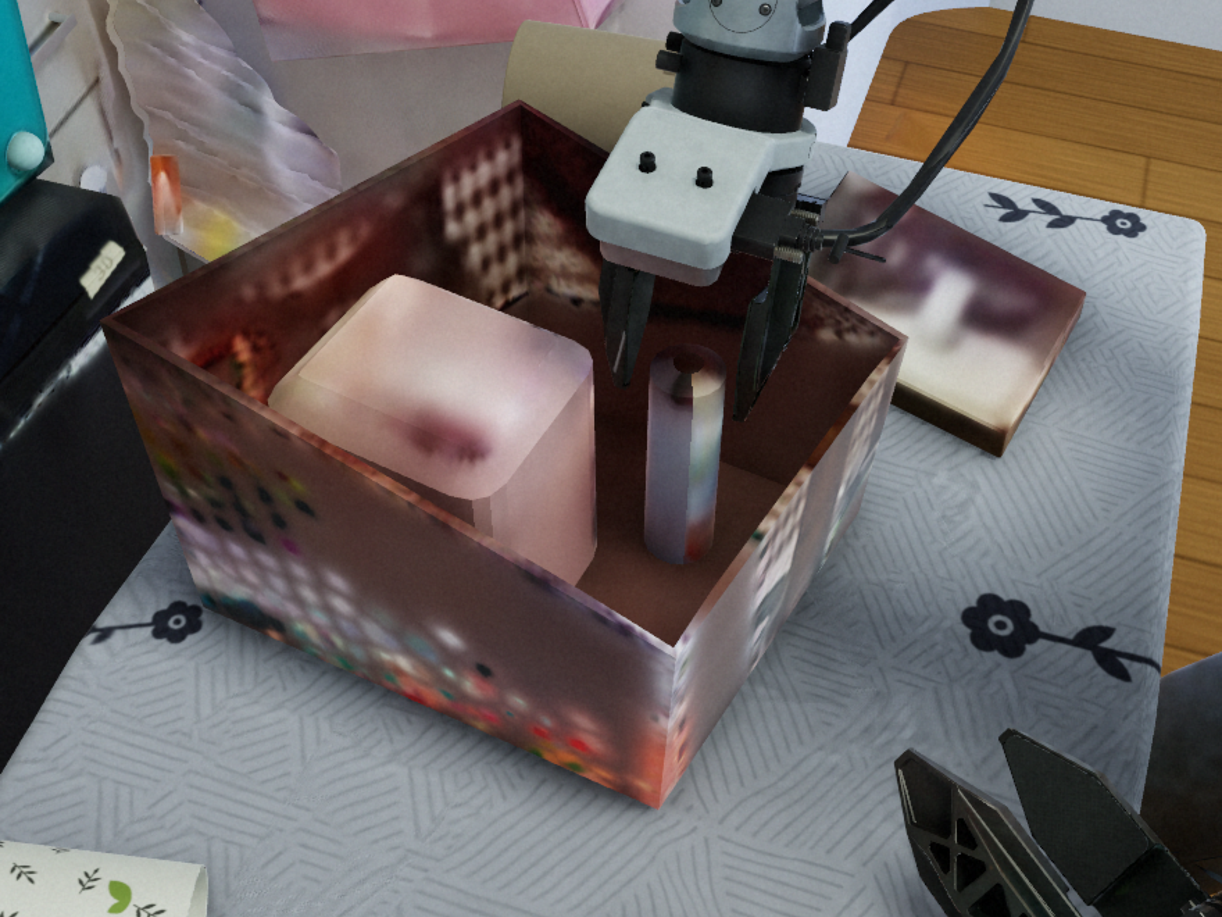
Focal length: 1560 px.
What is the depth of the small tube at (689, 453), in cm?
62.8
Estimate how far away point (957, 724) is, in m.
0.61
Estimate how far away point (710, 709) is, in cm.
58.3
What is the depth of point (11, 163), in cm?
106.0
